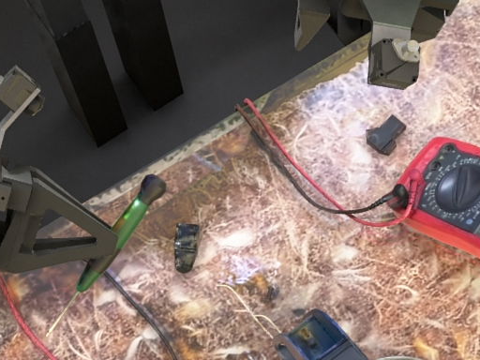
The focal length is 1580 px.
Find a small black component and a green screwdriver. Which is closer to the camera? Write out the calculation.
Small black component: pixel (182, 240), depth ≈ 133.8 cm
Green screwdriver: pixel (124, 222), depth ≈ 116.4 cm
Comparison: 116.4 < 133.8
Closer: green screwdriver
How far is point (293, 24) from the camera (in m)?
2.296
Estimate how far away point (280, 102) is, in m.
1.408
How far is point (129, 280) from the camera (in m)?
1.340
